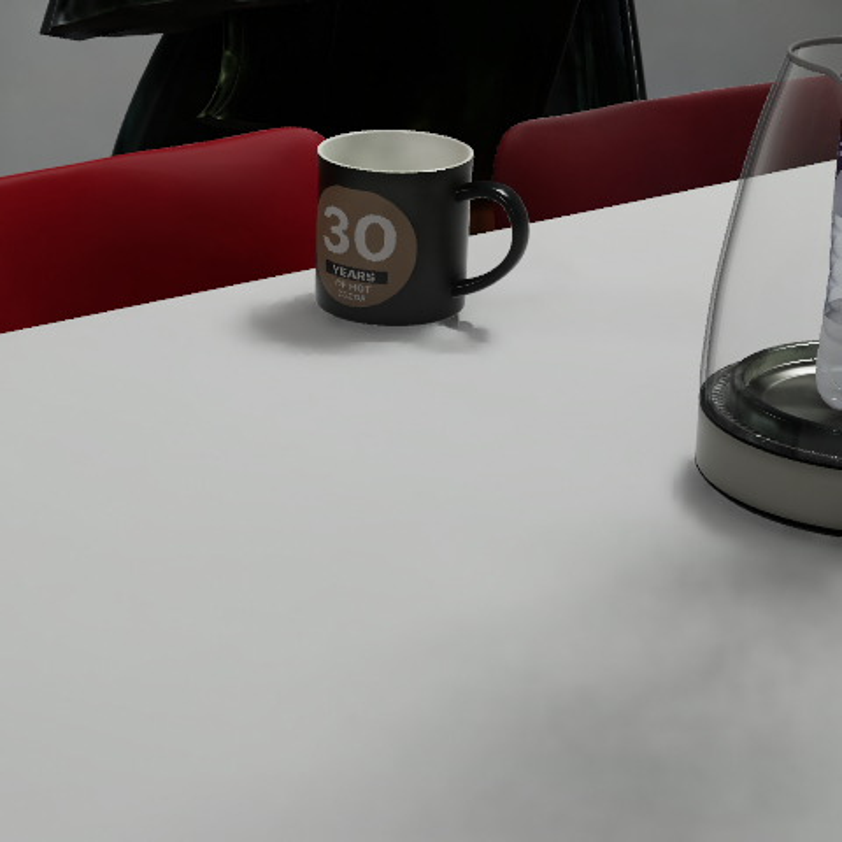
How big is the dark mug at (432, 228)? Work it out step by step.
True size ≈ 12.1 cm
Edges: (316, 227), (529, 229)
Size in the image = √((529 − 316)² + (229 − 227)²) = 213 px
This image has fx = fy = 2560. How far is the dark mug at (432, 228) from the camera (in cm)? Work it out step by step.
Distance = focal length × true size ÷ size in the image = 2560 × 12.1 ÷ 213 = 145.4 cm
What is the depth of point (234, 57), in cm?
209.8
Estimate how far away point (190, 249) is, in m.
1.672
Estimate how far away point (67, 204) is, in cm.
165.1
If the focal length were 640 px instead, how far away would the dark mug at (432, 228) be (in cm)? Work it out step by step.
Distance = focal length × true size ÷ size in the image = 640 × 12.1 ÷ 213 = 36.4 cm
